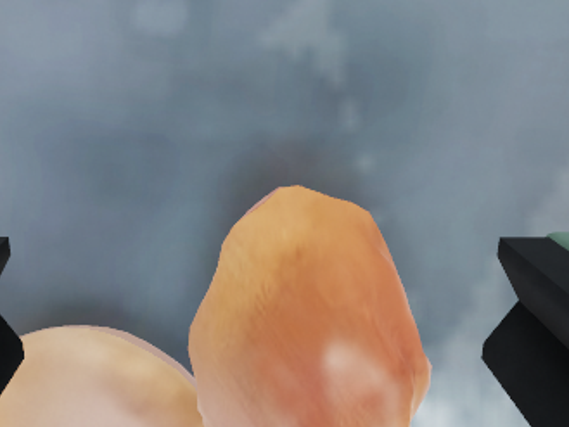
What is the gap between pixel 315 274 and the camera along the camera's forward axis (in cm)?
11.4

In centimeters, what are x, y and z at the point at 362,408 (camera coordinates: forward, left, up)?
(13.0, -1.8, -4.6)

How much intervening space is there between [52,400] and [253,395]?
0.181 feet

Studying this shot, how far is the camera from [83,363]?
13.5cm

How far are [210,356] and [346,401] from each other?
0.112 feet

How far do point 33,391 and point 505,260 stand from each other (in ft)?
0.390

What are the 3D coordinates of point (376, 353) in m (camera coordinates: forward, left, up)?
(0.120, -0.019, -0.031)

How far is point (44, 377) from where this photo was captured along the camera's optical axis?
0.135 m

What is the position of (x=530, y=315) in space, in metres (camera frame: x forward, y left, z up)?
(0.084, -0.036, -0.015)

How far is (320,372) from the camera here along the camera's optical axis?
12.4 cm

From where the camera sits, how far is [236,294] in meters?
0.118

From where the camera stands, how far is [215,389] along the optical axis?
0.417 ft

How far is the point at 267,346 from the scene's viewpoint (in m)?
0.121

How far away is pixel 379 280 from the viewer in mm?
118

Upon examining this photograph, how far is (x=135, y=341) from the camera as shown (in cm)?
14.3

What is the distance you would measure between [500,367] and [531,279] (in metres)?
0.017
